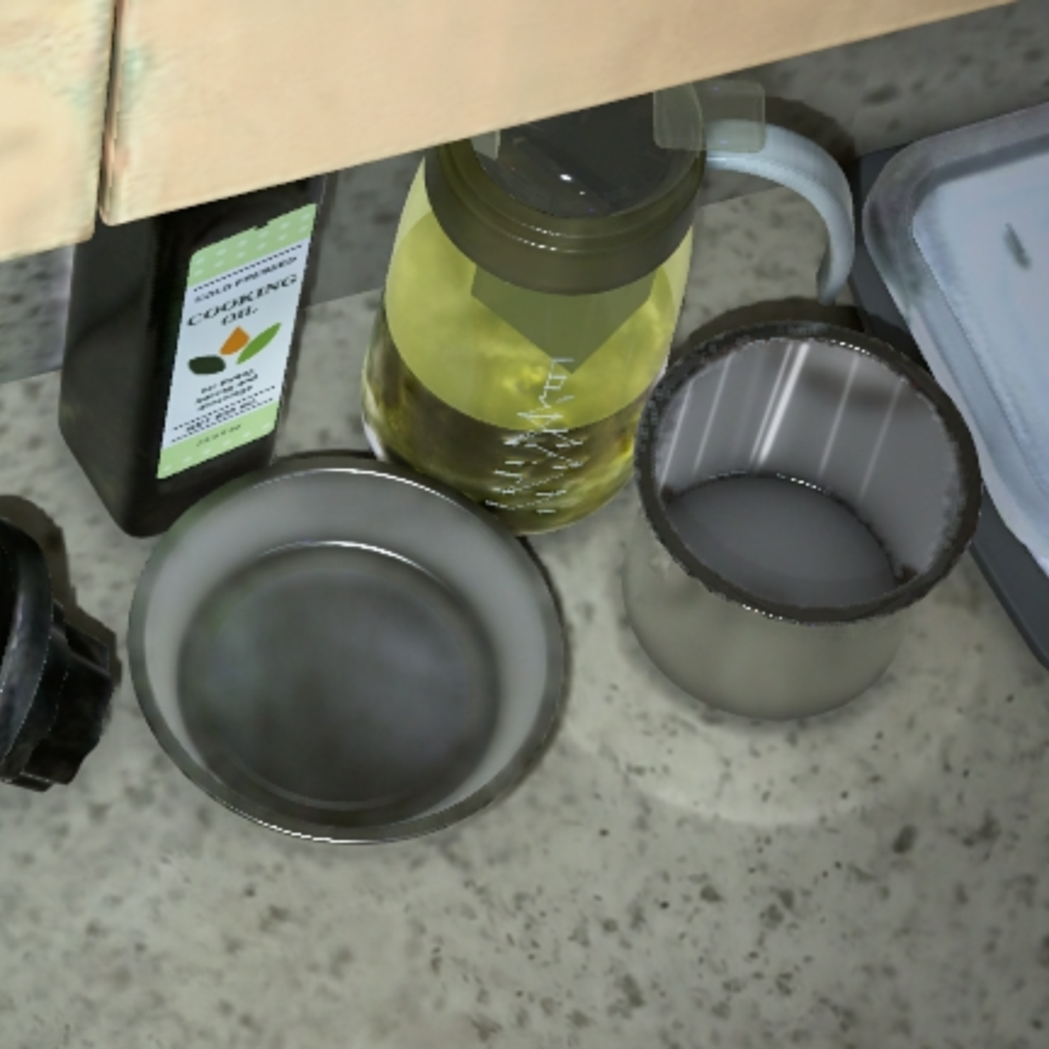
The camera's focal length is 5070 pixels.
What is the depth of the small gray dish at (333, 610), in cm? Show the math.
Actual size ≈ 13.2 cm
Opposite edges: (129, 650), (562, 650)
Size in pixels = 562 - 129 = 433 px
Distance from the camera = focal length × actual size / size in pixels = 5070 × 13.2 / 433 = 154.6 cm
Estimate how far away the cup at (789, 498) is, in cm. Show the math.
Actual size ≈ 12.3 cm
Opposite edges: (669, 679), (891, 347)
Size in pixels = √((891 - 669)² + (679 - 347)²) = 399 px
Distance from the camera = focal length × actual size / size in pixels = 5070 × 12.3 / 399 = 156.3 cm
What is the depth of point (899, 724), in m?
1.571
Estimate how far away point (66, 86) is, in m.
0.897
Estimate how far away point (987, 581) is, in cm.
159.6
